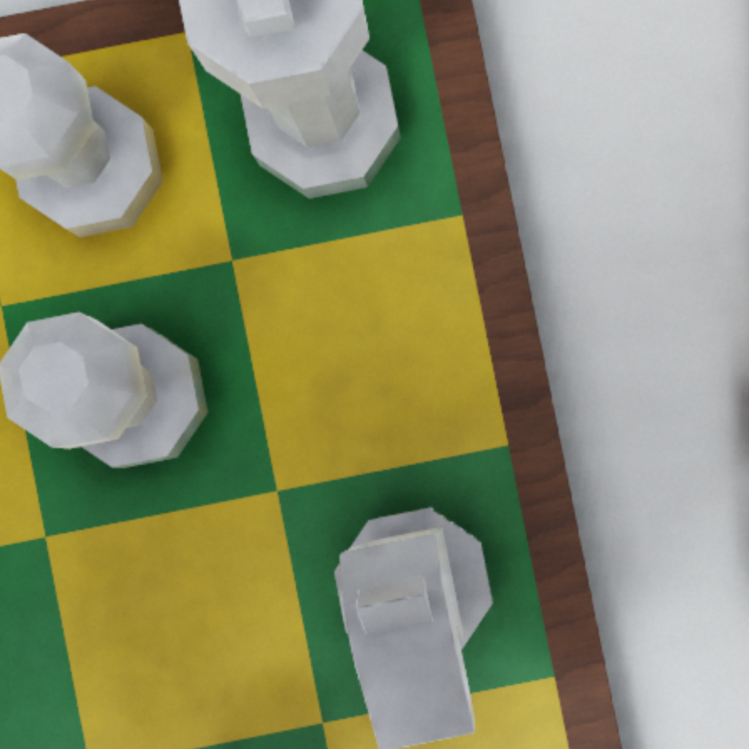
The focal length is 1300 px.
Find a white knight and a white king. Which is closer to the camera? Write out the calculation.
White knight: pixel (407, 569), depth ≈ 15.4 cm
White king: pixel (336, 127), depth ≈ 18.3 cm
Comparison: 15.4 < 18.3
Closer: white knight
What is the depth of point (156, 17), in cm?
20.0
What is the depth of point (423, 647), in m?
0.152
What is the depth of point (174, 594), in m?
0.198
